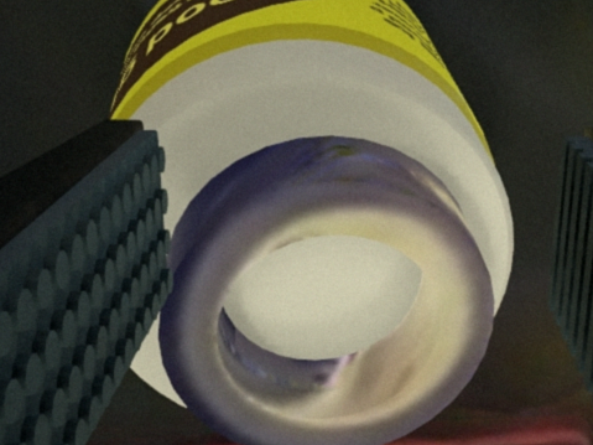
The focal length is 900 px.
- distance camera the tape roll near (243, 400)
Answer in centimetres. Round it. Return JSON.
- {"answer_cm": 15}
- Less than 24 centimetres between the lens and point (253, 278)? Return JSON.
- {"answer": true}
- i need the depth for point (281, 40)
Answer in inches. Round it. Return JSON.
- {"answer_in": 6}
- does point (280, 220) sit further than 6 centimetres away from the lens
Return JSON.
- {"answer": true}
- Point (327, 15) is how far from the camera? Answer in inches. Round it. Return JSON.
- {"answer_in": 6}
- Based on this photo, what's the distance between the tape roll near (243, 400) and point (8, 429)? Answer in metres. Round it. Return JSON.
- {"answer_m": 0.09}
